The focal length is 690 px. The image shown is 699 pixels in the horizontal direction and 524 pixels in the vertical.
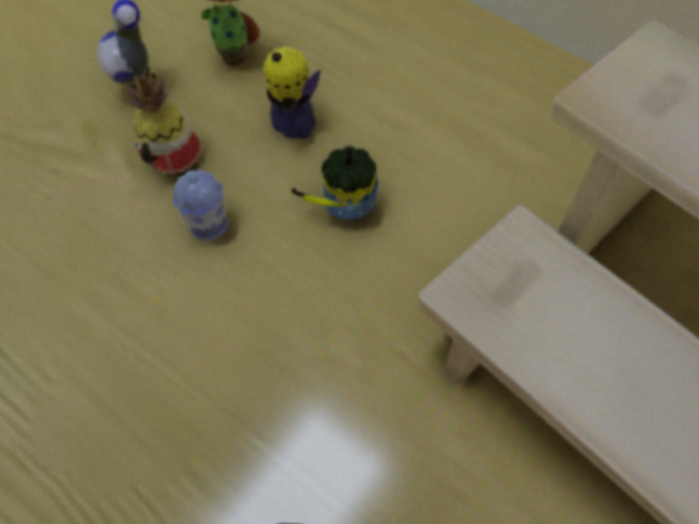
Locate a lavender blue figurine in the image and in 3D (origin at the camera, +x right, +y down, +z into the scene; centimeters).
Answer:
(198, 202), at (-7.0, -2.8, 32.3)

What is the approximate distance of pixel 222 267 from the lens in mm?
343

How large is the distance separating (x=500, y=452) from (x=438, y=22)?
0.271 metres

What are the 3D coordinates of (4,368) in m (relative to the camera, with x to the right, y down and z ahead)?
(-0.157, 0.049, 0.319)

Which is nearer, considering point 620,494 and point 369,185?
point 620,494

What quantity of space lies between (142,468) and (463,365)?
0.142 meters

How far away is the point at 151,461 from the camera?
29.6 centimetres

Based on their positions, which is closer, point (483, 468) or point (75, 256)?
point (483, 468)

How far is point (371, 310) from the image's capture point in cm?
32.9

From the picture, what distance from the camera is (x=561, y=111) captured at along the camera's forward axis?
0.805 ft

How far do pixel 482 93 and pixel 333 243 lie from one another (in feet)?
0.442

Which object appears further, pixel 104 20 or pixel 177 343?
pixel 104 20

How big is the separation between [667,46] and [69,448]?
0.294m

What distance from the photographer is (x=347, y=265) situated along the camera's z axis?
1.123ft

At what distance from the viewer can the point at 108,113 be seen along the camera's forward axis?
39.7cm

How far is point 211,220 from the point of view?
33.5 centimetres

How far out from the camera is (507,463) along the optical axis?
0.292m

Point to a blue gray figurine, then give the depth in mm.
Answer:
[113,53], 368 mm

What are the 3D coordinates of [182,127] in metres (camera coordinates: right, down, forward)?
(-0.086, -0.070, 0.355)
